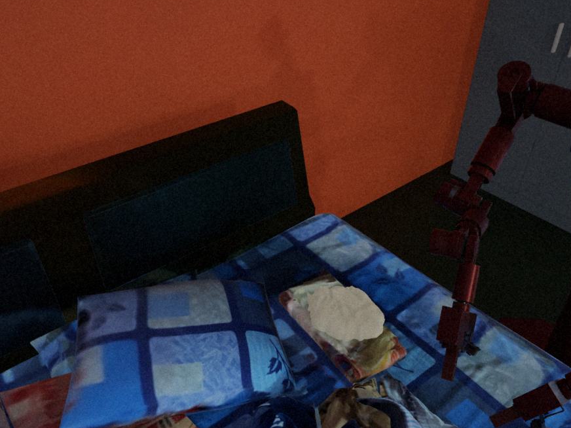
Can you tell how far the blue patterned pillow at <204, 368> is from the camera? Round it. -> 4 ft
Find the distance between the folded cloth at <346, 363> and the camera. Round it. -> 4 ft
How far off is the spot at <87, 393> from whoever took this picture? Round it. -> 4 ft
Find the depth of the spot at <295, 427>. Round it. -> 4 ft
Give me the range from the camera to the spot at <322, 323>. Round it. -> 4 ft
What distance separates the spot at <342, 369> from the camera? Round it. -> 4 ft
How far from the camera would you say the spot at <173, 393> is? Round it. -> 4 ft
